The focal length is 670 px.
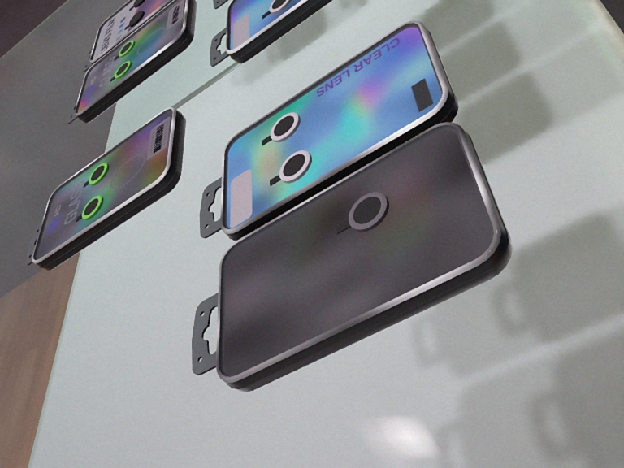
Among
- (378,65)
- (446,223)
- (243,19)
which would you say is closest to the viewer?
(446,223)

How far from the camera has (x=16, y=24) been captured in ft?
6.365

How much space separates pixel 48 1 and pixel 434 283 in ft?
6.615

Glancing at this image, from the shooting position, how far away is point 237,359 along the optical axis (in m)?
0.196

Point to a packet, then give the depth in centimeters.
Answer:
(171,37), 38.0 centimeters

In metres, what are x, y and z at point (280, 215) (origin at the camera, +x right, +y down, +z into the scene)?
(-0.010, -0.006, 0.219)

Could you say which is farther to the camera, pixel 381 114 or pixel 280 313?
pixel 381 114

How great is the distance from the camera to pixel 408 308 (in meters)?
0.171

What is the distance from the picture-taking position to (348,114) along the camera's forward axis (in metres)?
0.230

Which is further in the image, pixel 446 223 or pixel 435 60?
pixel 435 60

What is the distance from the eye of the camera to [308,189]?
0.220m

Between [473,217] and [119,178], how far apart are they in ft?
0.648

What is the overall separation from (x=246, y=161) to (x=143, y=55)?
0.174 m

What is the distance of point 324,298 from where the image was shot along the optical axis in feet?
0.615

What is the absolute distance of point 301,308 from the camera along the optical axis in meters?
0.191

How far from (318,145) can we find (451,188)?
6.4 centimetres

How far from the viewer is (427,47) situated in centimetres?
22.1

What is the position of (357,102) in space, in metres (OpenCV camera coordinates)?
(0.016, -0.045, 0.231)
